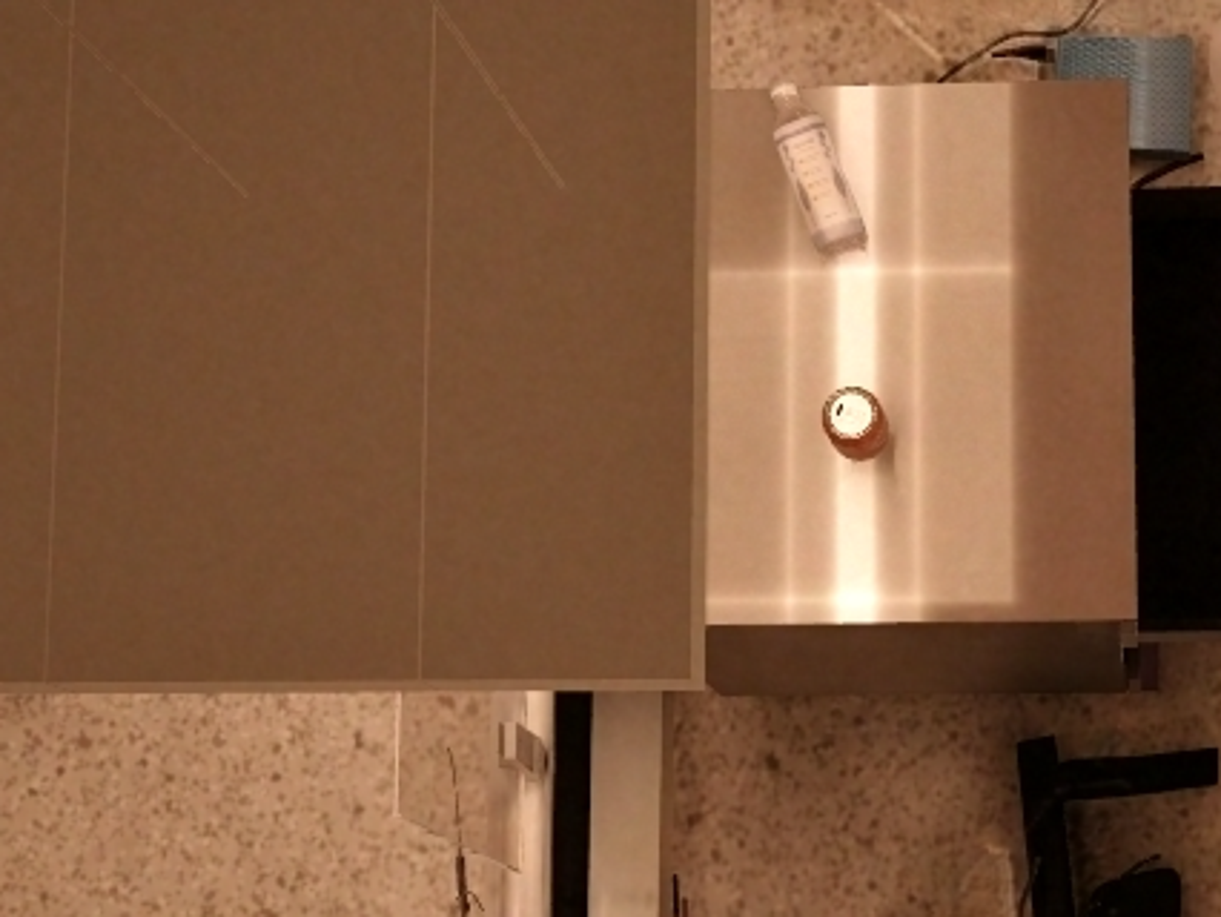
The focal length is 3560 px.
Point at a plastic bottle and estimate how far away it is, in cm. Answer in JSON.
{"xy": [815, 150], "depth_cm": 393.6}
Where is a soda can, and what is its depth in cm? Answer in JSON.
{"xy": [869, 428], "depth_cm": 381.1}
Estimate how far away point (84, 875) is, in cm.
482.5
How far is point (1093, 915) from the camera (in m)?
4.60
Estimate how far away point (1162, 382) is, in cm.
439.7
